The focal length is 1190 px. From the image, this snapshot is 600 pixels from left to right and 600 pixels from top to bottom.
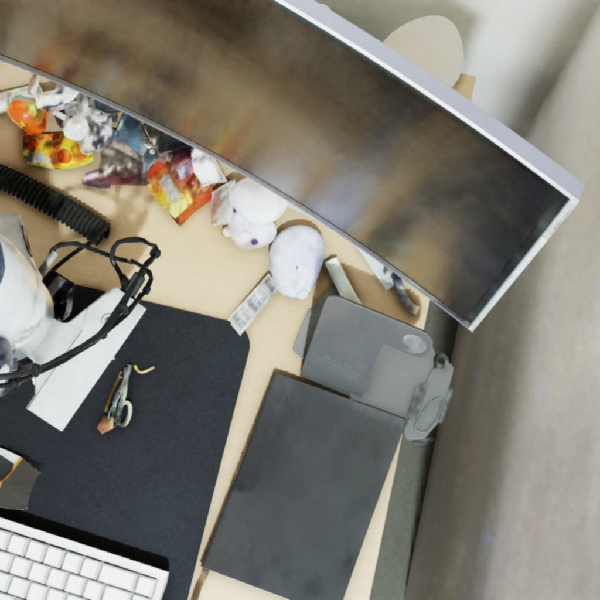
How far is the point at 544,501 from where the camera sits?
1036 mm

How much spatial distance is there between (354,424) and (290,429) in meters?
0.067

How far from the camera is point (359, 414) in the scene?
123.3 cm

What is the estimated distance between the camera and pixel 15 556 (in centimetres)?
117.1

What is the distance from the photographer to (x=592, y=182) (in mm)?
1137

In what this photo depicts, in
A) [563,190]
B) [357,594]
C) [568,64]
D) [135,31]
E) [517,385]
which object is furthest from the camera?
[568,64]

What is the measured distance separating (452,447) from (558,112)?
550 mm

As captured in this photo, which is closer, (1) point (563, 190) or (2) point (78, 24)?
(1) point (563, 190)

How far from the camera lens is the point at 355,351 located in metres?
1.196

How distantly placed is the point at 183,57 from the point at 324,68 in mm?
189

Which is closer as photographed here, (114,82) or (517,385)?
(114,82)

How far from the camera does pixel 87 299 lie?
1.268 metres

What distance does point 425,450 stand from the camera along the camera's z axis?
1.994 metres

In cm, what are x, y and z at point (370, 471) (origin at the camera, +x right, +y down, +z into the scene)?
(7.2, 17.6, 121.9)

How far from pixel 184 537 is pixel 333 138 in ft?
1.533

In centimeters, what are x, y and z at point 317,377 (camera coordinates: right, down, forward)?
(1.9, 8.1, 124.2)

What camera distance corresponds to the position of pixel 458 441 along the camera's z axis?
1698mm
